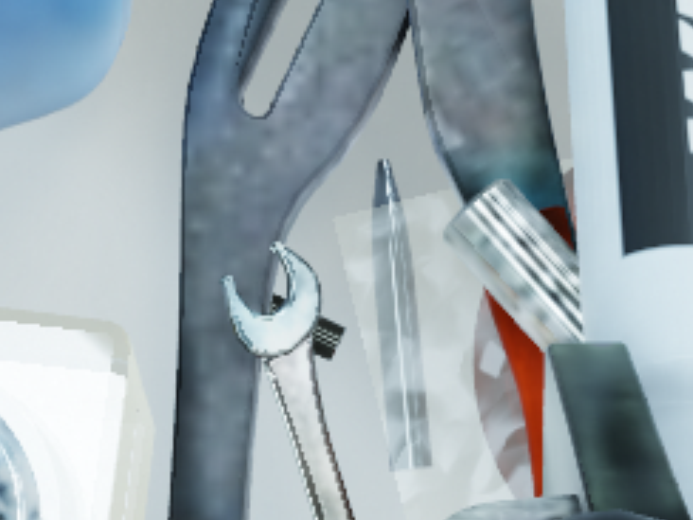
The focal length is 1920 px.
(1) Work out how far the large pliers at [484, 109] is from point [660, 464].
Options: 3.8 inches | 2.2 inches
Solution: 3.8 inches
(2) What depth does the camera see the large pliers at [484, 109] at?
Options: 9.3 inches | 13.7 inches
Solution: 9.3 inches
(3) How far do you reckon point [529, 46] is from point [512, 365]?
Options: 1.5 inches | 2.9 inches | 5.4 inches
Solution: 1.5 inches
